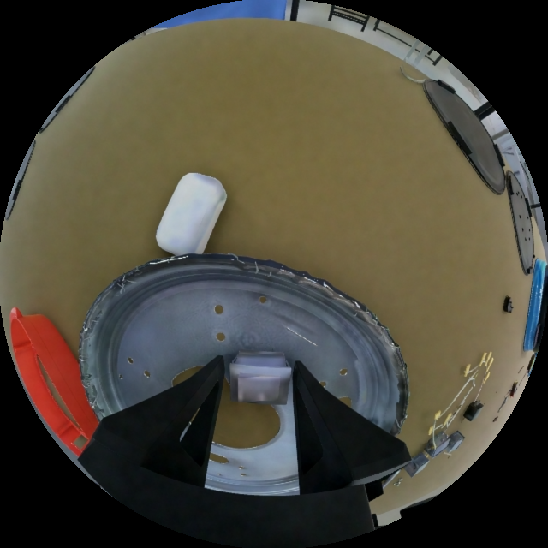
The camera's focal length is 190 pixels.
which of the white block seen at (204, 193) and the spot at pixel (239, 424) does the camera see from farther away -> the spot at pixel (239, 424)
which of the grey block seen at (259, 380) and the spot at pixel (281, 113) does the camera see from farther away -> the spot at pixel (281, 113)
Does the spot at pixel (336, 336) sit beyond the 8 centimeters mark from the camera? Return a boolean. -> true
Would you say the spot at pixel (174, 129) sits under 8 centimeters away from the camera? Return a boolean. -> false
